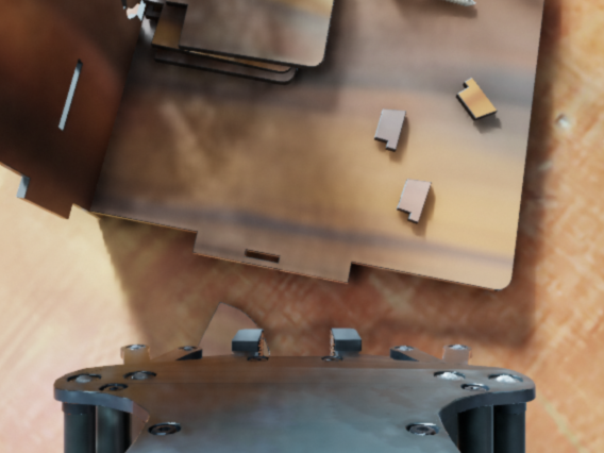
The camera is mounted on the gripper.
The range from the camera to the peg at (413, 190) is 219 millimetres.
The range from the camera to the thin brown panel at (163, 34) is 228 millimetres.
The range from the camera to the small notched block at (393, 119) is 225 millimetres.
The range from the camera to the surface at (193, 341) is 224 millimetres.
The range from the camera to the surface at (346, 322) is 226 millimetres.
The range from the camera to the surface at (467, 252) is 218 millimetres.
